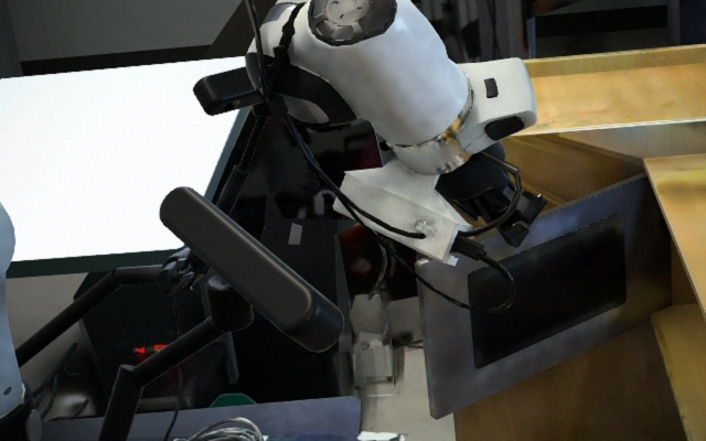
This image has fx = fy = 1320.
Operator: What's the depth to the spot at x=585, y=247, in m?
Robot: 1.37
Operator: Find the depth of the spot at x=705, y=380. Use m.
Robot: 1.32
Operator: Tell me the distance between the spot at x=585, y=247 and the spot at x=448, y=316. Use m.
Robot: 0.18
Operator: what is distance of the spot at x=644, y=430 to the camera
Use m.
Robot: 1.54
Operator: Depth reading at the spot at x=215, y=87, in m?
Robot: 1.28
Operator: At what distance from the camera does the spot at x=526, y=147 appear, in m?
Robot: 1.41
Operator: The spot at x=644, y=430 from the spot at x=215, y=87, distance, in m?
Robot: 0.65
